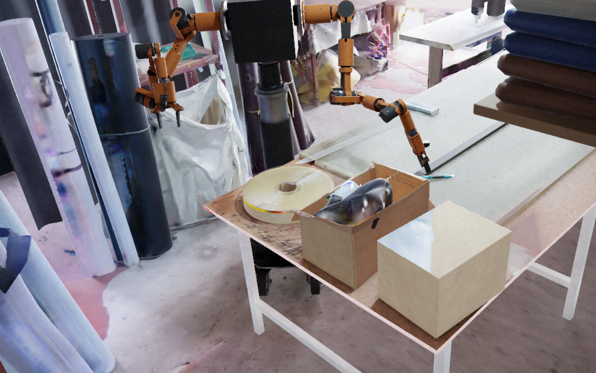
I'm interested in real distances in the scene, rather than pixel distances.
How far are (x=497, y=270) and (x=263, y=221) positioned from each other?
95.0 centimetres

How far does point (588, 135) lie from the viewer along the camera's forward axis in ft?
3.430

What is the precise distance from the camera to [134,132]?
3.191m

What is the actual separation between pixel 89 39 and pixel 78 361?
1677 millimetres

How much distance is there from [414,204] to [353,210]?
266mm

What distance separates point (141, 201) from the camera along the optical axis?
334.8cm

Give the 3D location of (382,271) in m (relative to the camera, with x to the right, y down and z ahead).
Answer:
(0.265, 0.267, 1.771)

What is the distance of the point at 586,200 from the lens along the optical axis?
7.334 feet

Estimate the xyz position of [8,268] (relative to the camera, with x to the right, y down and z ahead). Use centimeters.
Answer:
(-98.4, 28.0, 190.8)

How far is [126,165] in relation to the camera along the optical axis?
128.26 inches

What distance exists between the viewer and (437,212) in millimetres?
1835

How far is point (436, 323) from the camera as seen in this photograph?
64.68 inches

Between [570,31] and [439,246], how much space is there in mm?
788

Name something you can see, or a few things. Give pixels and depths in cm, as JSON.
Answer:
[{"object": "white rectangular block", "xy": [425, 108], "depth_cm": 301.2}, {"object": "closed beige carton", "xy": [420, 268], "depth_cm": 160.5}, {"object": "dark straightedge bar", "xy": [489, 129], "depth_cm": 275.3}]

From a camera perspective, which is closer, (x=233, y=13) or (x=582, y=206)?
(x=582, y=206)

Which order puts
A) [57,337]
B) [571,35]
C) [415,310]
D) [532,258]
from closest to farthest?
[571,35] < [415,310] < [532,258] < [57,337]

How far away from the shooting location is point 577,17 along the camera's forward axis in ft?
3.439

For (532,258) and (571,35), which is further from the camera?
(532,258)
